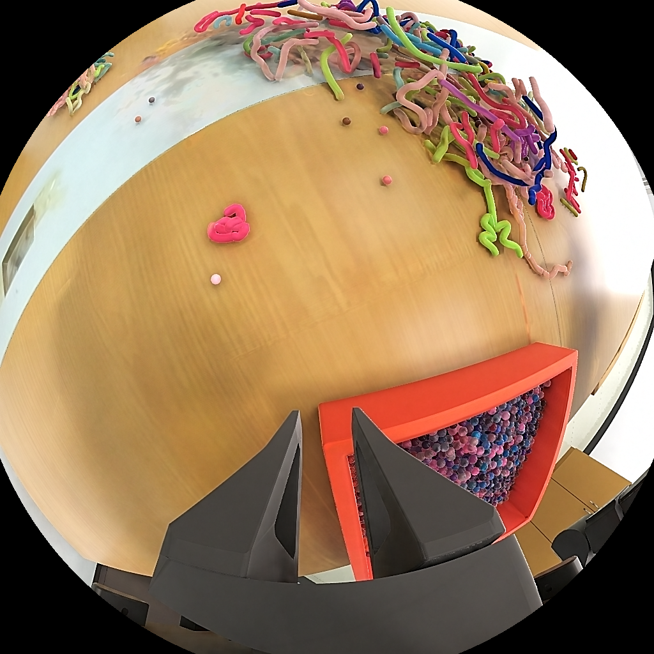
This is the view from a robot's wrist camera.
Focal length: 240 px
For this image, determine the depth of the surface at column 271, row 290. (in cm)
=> 16.4
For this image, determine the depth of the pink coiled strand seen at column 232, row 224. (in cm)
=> 14.9
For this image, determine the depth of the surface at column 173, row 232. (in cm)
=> 15.2
